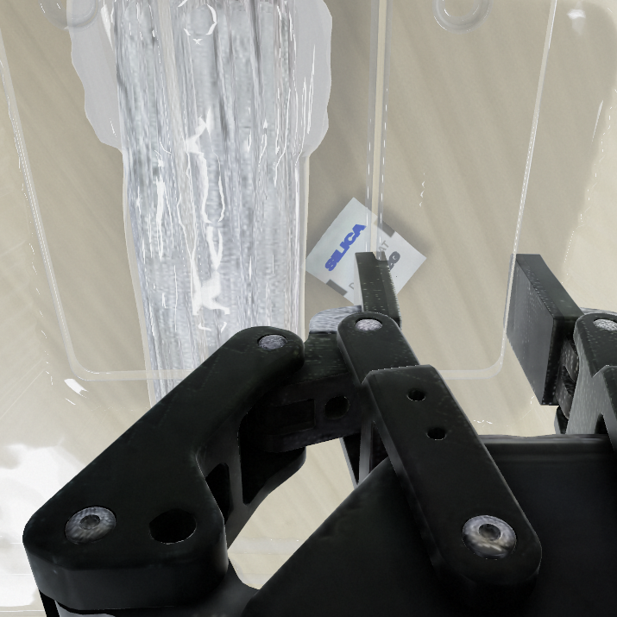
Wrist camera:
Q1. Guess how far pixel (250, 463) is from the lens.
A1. 12.2 centimetres

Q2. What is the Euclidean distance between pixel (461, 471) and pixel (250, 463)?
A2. 5.3 centimetres

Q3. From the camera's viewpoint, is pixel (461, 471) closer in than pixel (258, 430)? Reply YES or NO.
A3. YES

